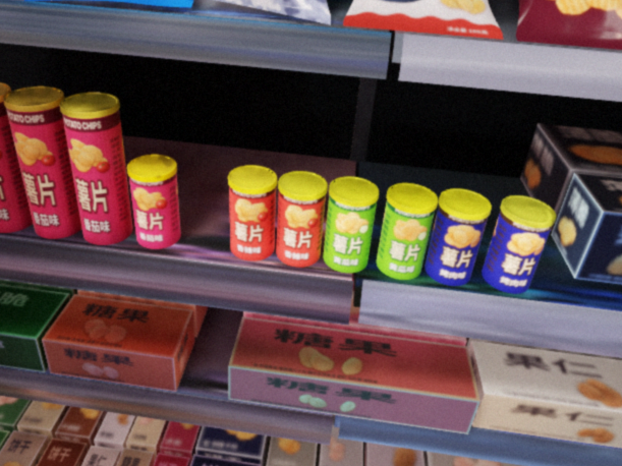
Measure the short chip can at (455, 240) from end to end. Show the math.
Physical span ~ 13.3 cm
Endpoints: (444, 284), (468, 190)
Span in pixels = sqrt((468 - 444)**2 + (284 - 190)**2) = 97 px
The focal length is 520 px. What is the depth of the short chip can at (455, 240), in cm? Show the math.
Depth = focal length * physical span / span in pixels = 520 * 13.3 / 97 = 71.3 cm
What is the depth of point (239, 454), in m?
1.07
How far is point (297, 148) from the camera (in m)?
1.03
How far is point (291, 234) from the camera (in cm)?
70.6
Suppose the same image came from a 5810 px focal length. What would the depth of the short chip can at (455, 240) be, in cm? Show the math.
Depth = focal length * physical span / span in pixels = 5810 * 13.3 / 97 = 796.6 cm
